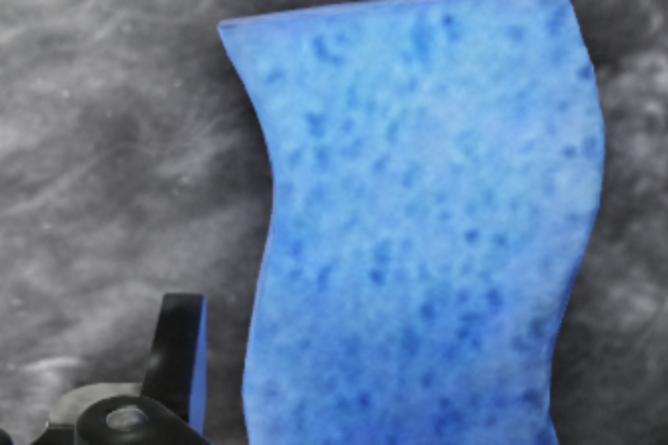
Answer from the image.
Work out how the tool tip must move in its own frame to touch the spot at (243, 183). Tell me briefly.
Shift 3.9 centimeters left, 1.0 centimeters up and 5.1 centimeters forward.
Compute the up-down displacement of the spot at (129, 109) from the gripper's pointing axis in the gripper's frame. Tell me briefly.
It's 2.8 centimeters up.
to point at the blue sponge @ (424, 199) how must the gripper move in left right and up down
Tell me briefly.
I'd say 0.0 centimeters left and 1.5 centimeters up.
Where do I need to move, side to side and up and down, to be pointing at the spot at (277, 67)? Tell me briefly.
Correction is 3.1 centimeters left and 4.2 centimeters up.
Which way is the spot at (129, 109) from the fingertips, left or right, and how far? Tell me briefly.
Close to 6.5 centimeters left.
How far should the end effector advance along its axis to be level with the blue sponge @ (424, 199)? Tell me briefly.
I'd say 2.7 centimeters.
